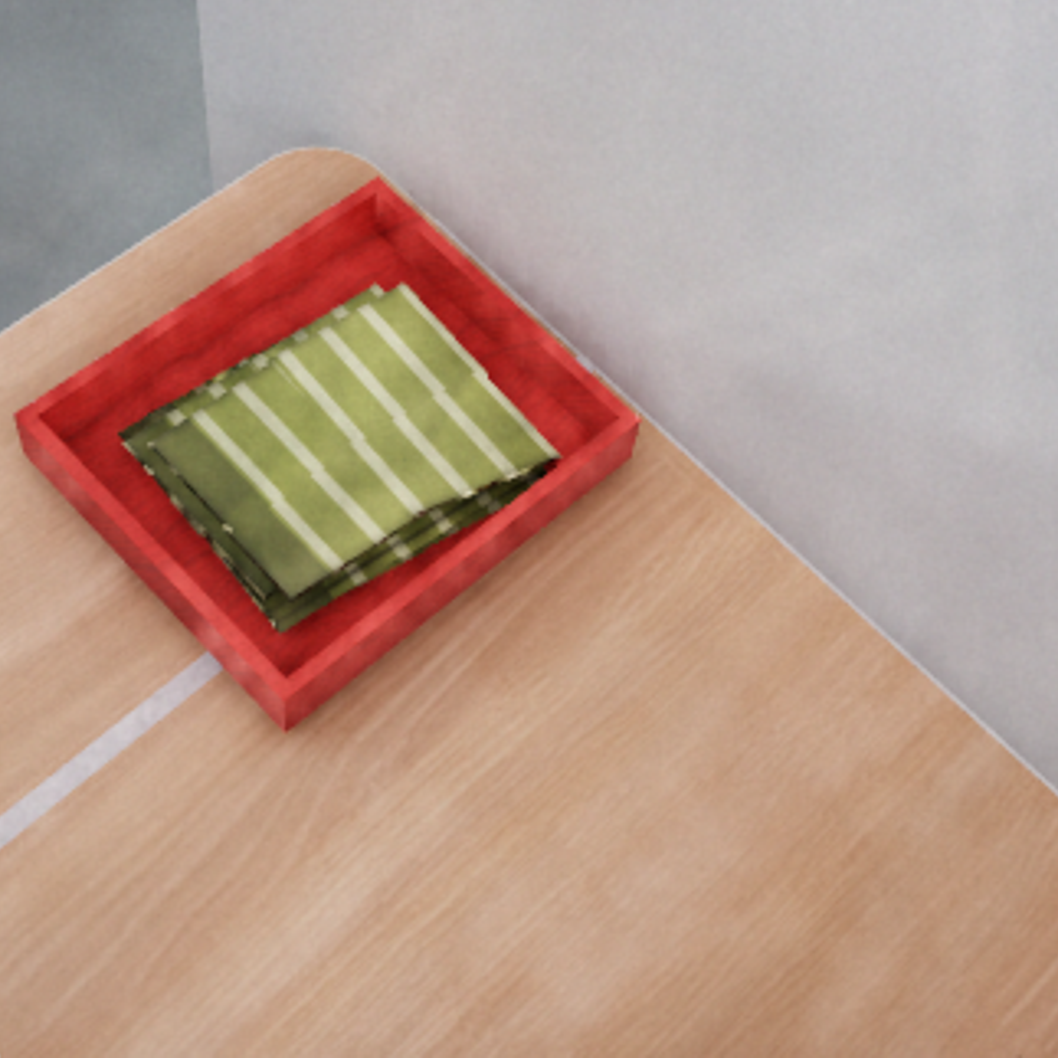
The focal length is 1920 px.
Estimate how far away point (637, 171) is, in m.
0.913
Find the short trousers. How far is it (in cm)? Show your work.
Location: (342, 404)
Opposite edges: (197, 533), (484, 370)
Apparent span = sqrt((484 - 197)**2 + (533 - 370)**2) = 330 px
Actual span ~ 17.3 cm
Distance from the camera = focal length * actual span / apparent span = 1920 * 17.3 / 330 = 100.7 cm
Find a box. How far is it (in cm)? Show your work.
Location: (171, 361)
Opposite edges: (142, 579), (502, 291)
Apparent span = sqrt((502 - 142)**2 + (579 - 291)**2) = 461 px
Actual span ~ 24.1 cm
Distance from the camera = focal length * actual span / apparent span = 1920 * 24.1 / 461 = 100.4 cm
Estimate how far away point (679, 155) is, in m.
0.879
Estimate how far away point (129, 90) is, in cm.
204.6
